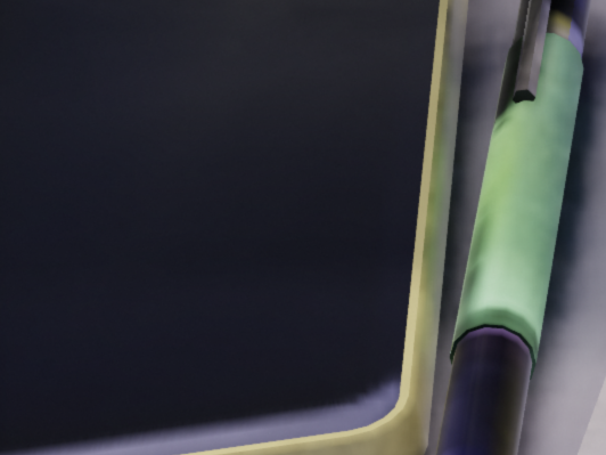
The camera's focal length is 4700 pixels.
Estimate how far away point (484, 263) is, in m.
0.603
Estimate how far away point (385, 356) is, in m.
0.591
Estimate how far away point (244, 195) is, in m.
0.631
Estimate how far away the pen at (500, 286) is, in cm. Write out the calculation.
Actual span ≈ 1.1 cm
Edge pixels: (463, 279), (546, 295)
Span in pixels = √((546 − 463)² + (295 − 279)²) = 85 px
Distance = focal length × actual span / span in pixels = 4700 × 1.1 / 85 = 60.8 cm
